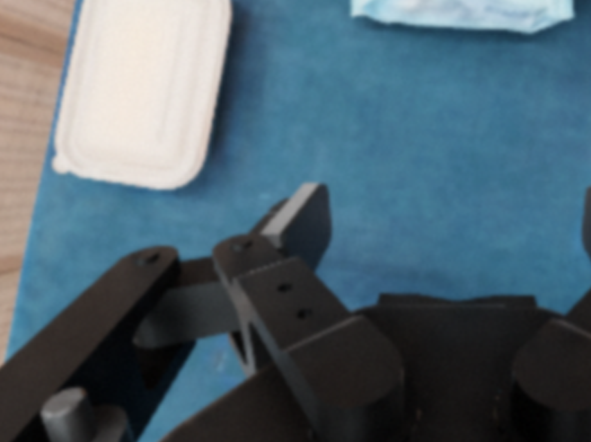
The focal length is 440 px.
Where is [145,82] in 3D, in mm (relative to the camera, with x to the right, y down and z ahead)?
(-114, -126, 433)

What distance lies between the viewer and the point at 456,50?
36.7 cm

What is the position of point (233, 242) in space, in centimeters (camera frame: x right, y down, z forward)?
(-1.0, 0.3, 11.3)

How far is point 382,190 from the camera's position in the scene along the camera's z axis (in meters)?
0.41

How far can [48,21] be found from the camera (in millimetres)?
923

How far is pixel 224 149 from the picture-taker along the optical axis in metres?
0.46

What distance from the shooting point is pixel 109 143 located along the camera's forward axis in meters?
0.45

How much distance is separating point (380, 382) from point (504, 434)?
18 mm

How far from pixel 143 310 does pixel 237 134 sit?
36.6cm

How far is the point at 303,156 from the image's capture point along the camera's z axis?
1.419 ft

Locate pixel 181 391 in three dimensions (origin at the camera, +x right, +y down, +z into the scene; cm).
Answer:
(-8.3, 15.0, 49.8)

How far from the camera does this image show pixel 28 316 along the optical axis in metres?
0.55

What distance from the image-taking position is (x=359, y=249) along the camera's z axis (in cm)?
42.1

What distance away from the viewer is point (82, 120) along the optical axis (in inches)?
18.00

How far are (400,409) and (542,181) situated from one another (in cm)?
36.4
